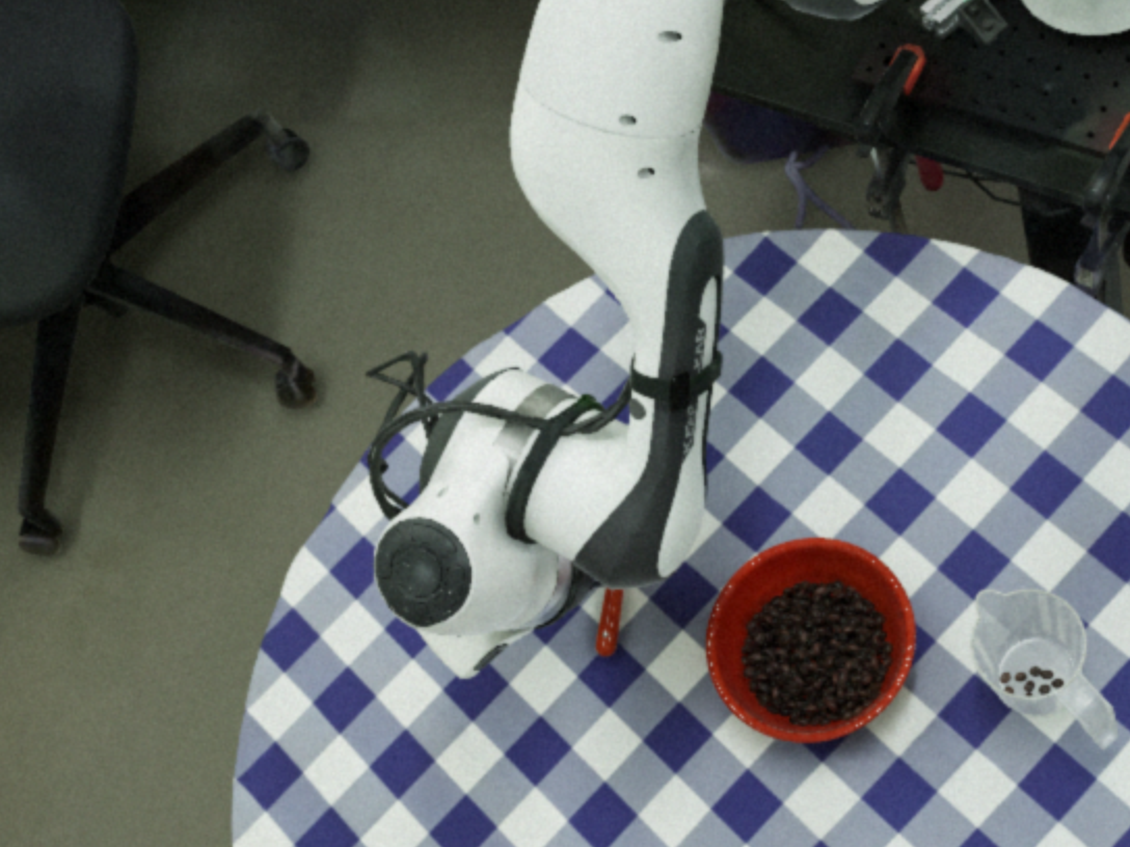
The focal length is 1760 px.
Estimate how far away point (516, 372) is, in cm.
116.8
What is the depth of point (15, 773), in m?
2.399
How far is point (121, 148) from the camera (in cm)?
218.7
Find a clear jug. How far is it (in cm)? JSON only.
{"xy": [1027, 640], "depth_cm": 136.5}
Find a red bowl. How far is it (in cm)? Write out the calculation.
Location: (721, 646)
Edge pixels: (706, 640), (915, 640)
Span in pixels = 915 - 706 = 209 px
Physical span ≈ 16.3 cm
Depth = focal length × physical span / span in pixels = 1760 × 16.3 / 209 = 137.3 cm
